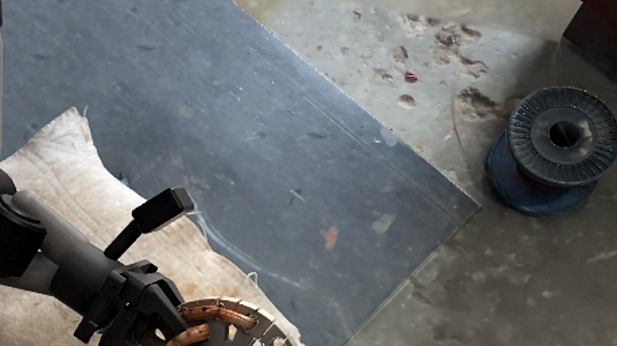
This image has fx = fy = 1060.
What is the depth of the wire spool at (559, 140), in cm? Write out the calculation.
Actual size ≈ 18.0 cm
Edges: (513, 203), (594, 95)
Apparent size = √((594 − 513)² + (203 − 95)²) = 135 px
Distance from the camera = focal length × actual size ÷ apparent size = 1060 × 18.0 ÷ 135 = 141.3 cm
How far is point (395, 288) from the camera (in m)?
1.45
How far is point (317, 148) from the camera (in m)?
1.52
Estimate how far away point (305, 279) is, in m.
1.45
